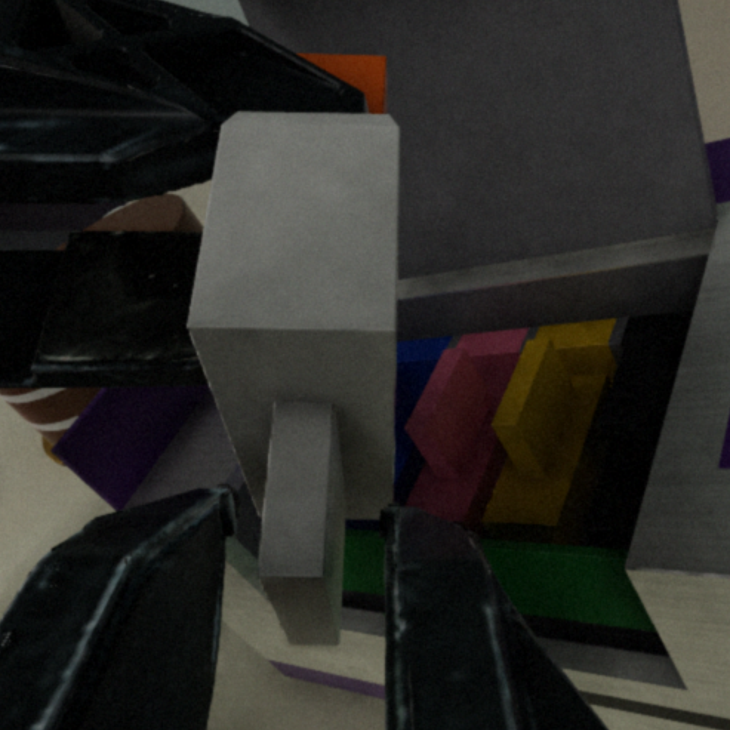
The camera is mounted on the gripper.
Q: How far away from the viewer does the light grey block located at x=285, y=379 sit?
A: 75 mm
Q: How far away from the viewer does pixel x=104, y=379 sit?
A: 128 mm
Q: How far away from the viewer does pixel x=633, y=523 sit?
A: 150 mm
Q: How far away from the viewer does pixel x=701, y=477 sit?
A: 121 mm
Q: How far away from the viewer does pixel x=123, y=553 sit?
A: 57 mm
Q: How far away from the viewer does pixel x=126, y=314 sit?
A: 129 mm
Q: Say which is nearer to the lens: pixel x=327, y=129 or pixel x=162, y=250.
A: pixel x=327, y=129
